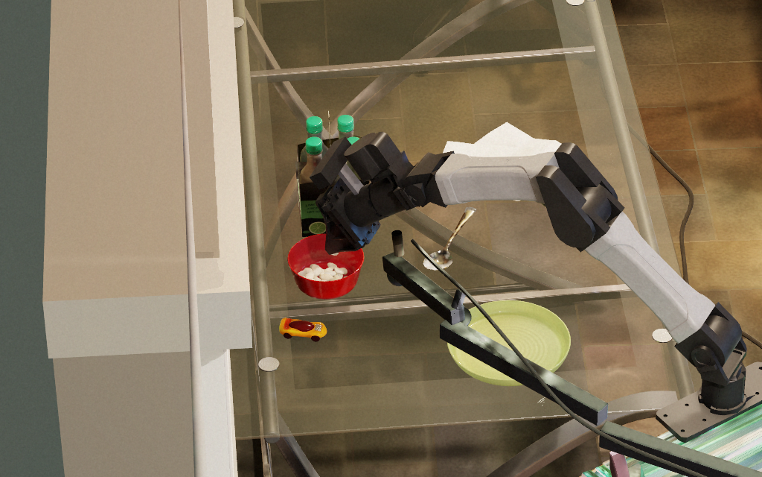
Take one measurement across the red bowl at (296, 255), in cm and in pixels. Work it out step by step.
Actual size ≈ 11.6 cm
Edges: (288, 252), (357, 281)
Apparent size = √((357 - 288)² + (281 - 252)²) = 75 px
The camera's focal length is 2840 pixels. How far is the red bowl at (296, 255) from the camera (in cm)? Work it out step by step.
Distance from the camera = focal length · actual size / apparent size = 2840 · 11.6 / 75 = 439.3 cm
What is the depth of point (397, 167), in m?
4.187
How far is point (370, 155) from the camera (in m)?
4.185
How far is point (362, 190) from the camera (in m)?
4.246
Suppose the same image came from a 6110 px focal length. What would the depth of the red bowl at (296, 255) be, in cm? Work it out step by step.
Distance from the camera = focal length · actual size / apparent size = 6110 · 11.6 / 75 = 945.0 cm
